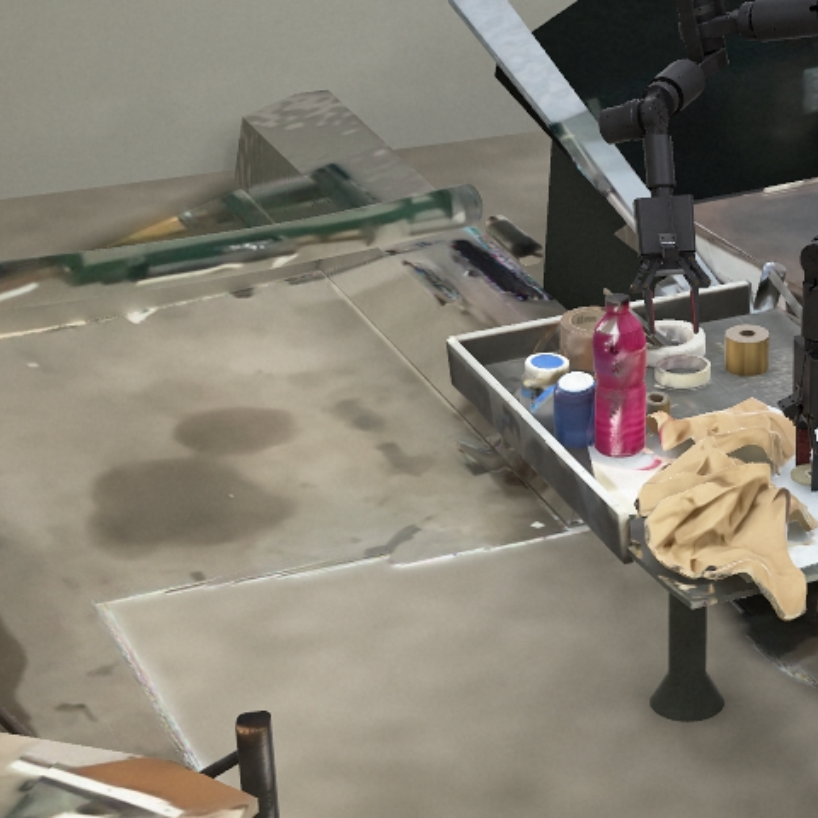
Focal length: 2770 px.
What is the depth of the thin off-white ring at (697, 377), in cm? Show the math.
Real size ≈ 9.0 cm
Edges: (656, 371), (710, 371)
Size in pixels = 710 − 656 = 54 px
Depth = focal length × real size / size in pixels = 2770 × 9.0 / 54 = 461.7 cm
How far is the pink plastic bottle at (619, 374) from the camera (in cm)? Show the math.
Real size ≈ 24.2 cm
Edges: (617, 311), (622, 458)
Size in pixels = √((622 − 617)² + (458 − 311)²) = 147 px
Depth = focal length × real size / size in pixels = 2770 × 24.2 / 147 = 456.0 cm
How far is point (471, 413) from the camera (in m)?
6.179
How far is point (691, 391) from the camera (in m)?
4.576
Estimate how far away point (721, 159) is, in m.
5.613
